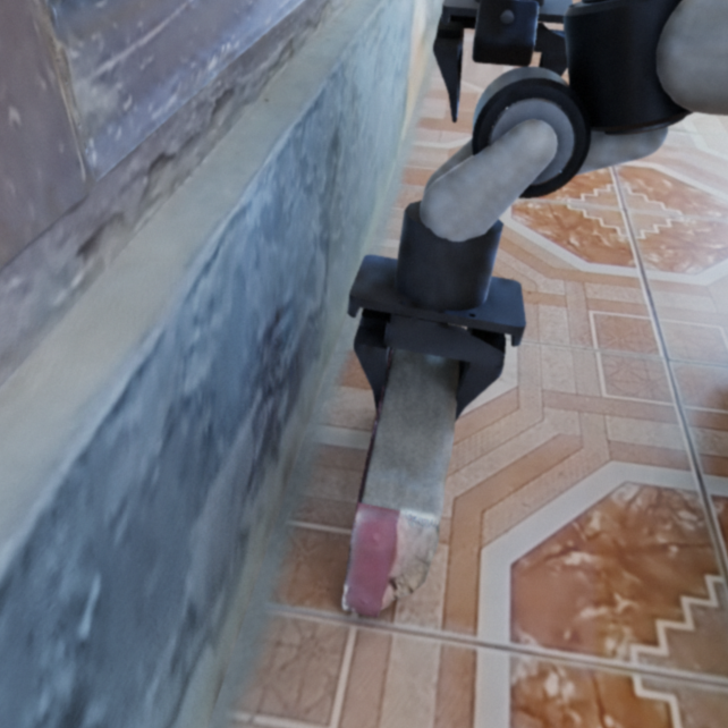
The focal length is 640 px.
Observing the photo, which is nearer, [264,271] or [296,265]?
[264,271]

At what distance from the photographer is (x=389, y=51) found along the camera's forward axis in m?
0.744

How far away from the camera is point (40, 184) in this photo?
0.212 meters

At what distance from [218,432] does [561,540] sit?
0.843 ft

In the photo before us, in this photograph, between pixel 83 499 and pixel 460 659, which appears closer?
pixel 83 499

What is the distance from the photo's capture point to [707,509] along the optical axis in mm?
460

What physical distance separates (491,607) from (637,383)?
0.868ft

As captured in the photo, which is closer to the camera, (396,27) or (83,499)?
(83,499)

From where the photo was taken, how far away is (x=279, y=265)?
1.279 ft

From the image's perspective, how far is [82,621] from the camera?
0.684ft

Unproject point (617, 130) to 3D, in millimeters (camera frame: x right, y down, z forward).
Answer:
(124, -114, 310)

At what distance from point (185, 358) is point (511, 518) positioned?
0.921 feet

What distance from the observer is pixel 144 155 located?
279mm

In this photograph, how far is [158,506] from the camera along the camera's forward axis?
25.6cm

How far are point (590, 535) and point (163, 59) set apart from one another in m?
0.385

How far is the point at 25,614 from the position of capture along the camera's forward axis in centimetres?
17.8

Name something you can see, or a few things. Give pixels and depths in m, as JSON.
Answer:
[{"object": "grey block", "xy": [412, 437], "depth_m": 0.372}]

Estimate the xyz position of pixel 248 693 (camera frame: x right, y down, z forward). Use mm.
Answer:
(-64, 183, 363)
